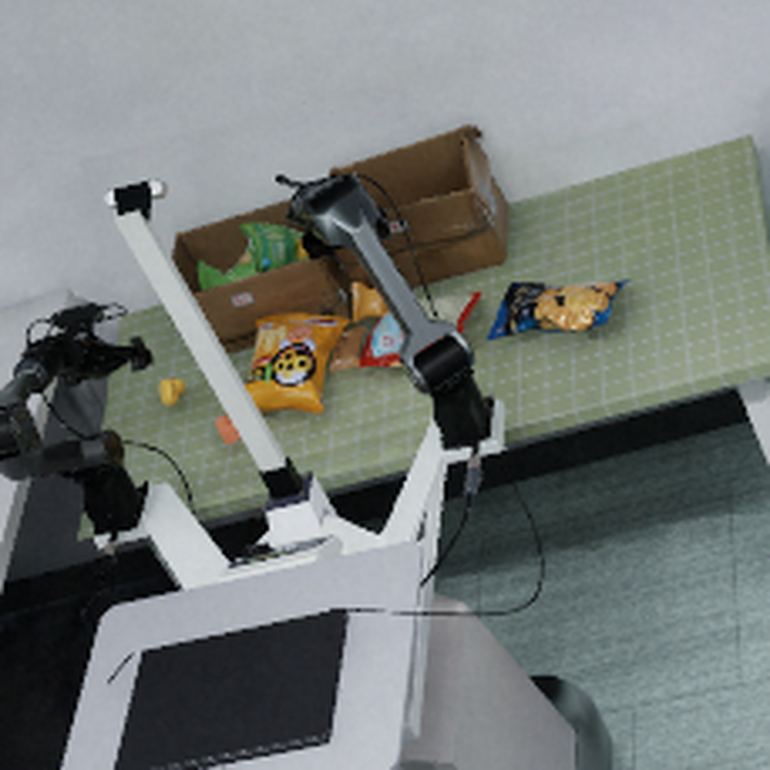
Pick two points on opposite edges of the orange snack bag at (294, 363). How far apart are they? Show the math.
Physical size ≈ 12.8 cm
Opposite edges: (252, 357), (325, 369)
Size in the image = √((325 − 252)² + (369 − 357)²) = 74 px
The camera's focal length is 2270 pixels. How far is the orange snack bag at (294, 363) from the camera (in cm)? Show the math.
Distance from the camera = focal length × physical size ÷ size in the image = 2270 × 12.8 ÷ 74 = 392.6 cm
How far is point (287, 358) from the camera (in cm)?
385.6
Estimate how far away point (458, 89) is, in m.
3.957
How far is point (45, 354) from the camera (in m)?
3.462
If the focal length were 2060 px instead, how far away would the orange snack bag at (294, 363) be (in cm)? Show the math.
Distance from the camera = focal length × physical size ÷ size in the image = 2060 × 12.8 ÷ 74 = 356.3 cm
